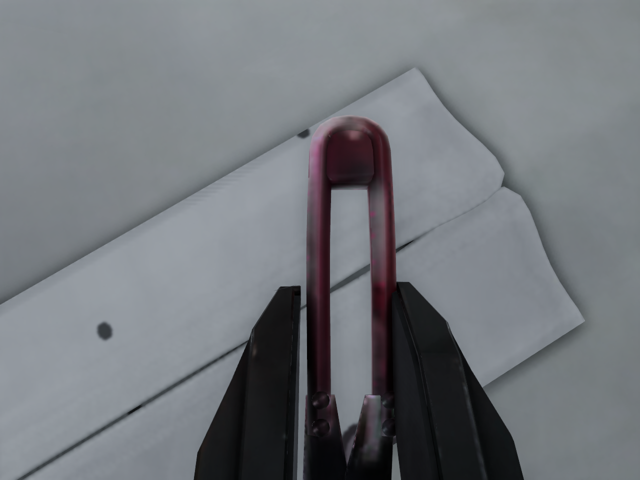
**Can you see whether the red handled thread snips at x=332, y=149 or the spot at x=327, y=76 is farther from the camera?**
The spot at x=327, y=76, by depth.

**What depth does the camera see the spot at x=457, y=174 at?**
Around 182 millimetres.

**the depth at the spot at x=79, y=245?**
That's 185 millimetres.

**how far away is the spot at x=260, y=200 from the camera in this shot**
Approximately 182 millimetres.

**does the camera sit more than 250 millimetres from the spot at x=484, y=223**
No

**How far does the camera sit from the spot at x=104, y=281?**
Approximately 177 millimetres.

